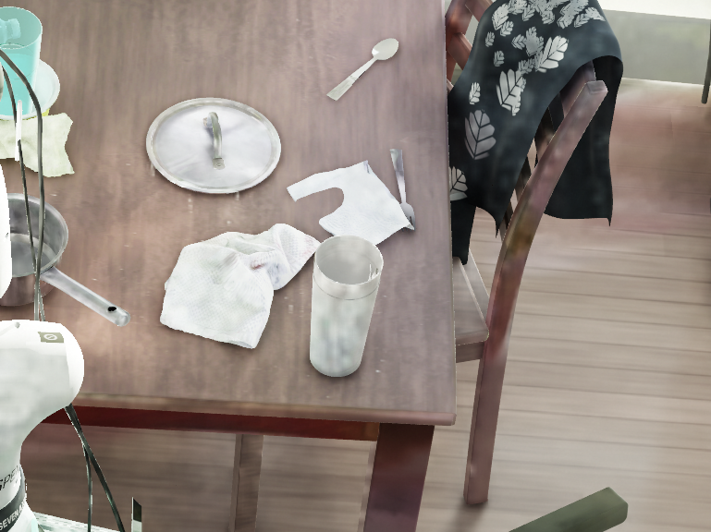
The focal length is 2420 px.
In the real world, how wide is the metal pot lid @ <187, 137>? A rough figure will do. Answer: 19 cm
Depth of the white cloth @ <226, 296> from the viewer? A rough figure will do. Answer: 331 cm
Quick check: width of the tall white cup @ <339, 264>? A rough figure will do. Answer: 8 cm
